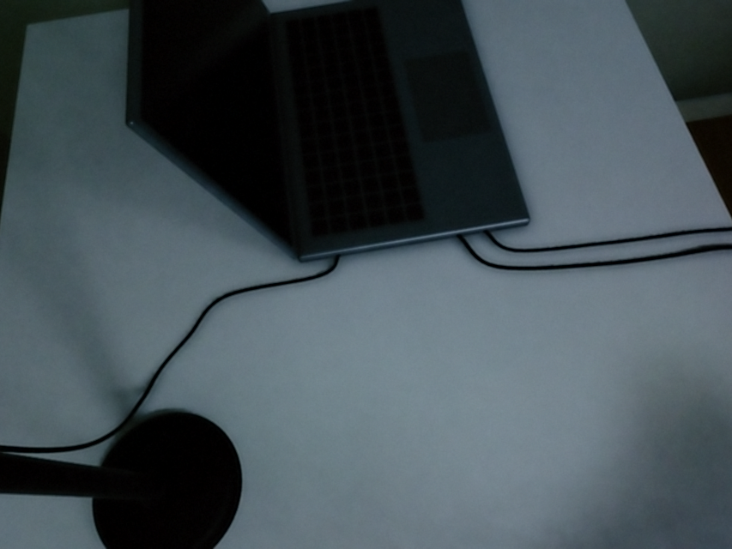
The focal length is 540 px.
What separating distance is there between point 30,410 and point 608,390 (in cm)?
49.0

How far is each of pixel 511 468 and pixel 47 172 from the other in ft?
1.759

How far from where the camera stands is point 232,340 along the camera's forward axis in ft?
1.586

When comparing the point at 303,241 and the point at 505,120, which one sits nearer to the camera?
the point at 303,241

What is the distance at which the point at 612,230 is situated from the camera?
1.652ft

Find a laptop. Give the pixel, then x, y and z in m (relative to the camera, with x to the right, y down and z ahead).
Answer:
[329, 151], at (-0.036, -0.123, 0.543)

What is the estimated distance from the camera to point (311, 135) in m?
0.551

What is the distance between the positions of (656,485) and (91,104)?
66.1 centimetres

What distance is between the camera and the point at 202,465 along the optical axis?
0.428 m

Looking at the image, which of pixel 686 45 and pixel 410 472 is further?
pixel 686 45

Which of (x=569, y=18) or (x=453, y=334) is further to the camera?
(x=569, y=18)

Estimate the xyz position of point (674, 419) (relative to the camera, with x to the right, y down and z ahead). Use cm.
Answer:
(24.8, 11.6, 43.4)

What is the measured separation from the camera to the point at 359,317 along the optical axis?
0.485m

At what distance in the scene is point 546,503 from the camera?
41.5 centimetres

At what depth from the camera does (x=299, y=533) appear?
0.418m

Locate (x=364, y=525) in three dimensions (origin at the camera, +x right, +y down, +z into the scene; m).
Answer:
(-0.001, 0.193, 0.417)

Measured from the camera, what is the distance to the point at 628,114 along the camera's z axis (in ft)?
1.819

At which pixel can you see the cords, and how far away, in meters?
(511, 267), 0.491 meters

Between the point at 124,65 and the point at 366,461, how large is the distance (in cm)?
51.3
